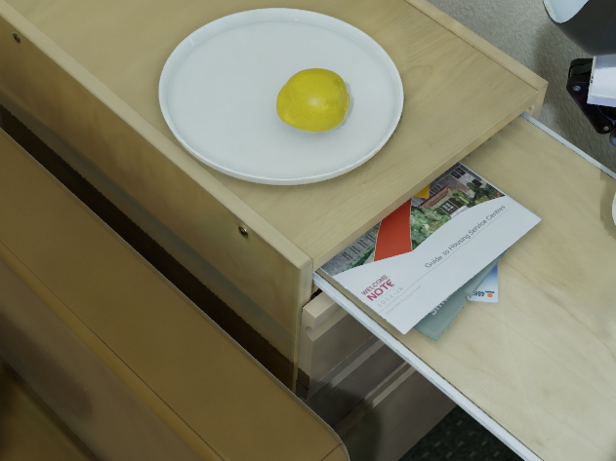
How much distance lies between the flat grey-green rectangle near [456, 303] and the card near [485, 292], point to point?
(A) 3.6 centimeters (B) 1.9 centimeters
(A) 3.6 centimeters

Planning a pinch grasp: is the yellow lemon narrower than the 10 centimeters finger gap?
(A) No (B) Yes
(B) Yes

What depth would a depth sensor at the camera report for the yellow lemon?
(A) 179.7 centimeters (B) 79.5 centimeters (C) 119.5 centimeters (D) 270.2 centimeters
(C) 119.5 centimeters

